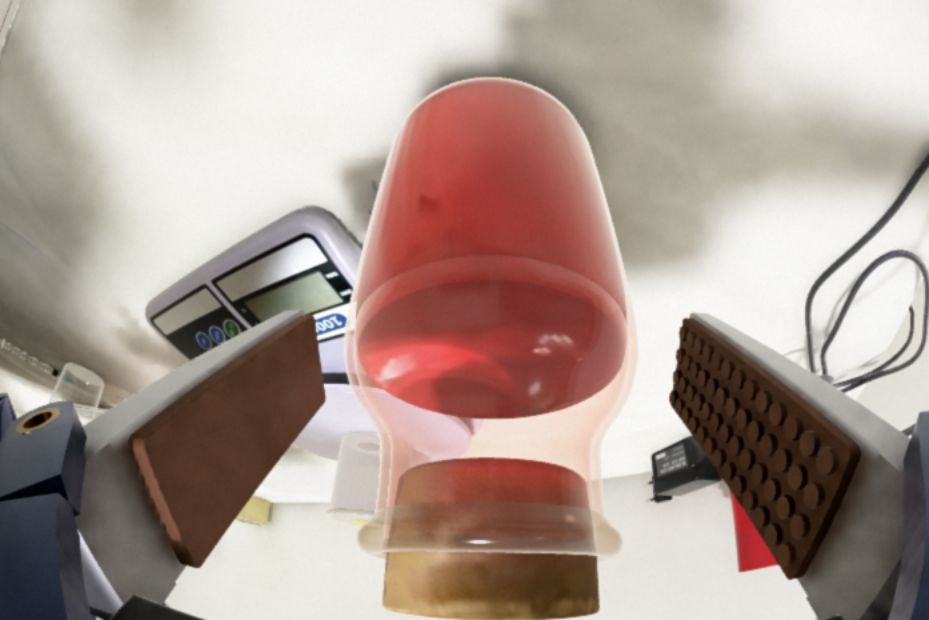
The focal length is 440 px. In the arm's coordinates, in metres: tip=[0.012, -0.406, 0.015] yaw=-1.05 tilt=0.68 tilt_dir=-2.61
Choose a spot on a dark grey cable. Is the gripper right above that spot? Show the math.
Dark grey cable: pixel (835, 330)
Where the gripper would land: (496, 149)
Offset right in the image ≈ 0.208 m
Offset up in the image ≈ -0.089 m
Image right, in the arm's axes = (cos(yaw), sin(yaw)) = (cos(-1.05), sin(-1.05)) = (0.498, -0.867)
Image up, in the arm's axes = (-sin(yaw), cos(yaw)) = (0.867, 0.498)
Move = offset right * image right + offset up * image up = 0.208 * (0.498, -0.867) + (-0.089) * (0.867, 0.498) = (0.026, -0.225) m
New position = tip + move = (0.012, -0.406) + (0.026, -0.225) = (0.038, -0.631) m
Distance to move = sqrt(0.026^2 + (-0.225)^2) = 0.226 m
Lined up (within 0.02 m)? 0.226 >= 0.02, so no
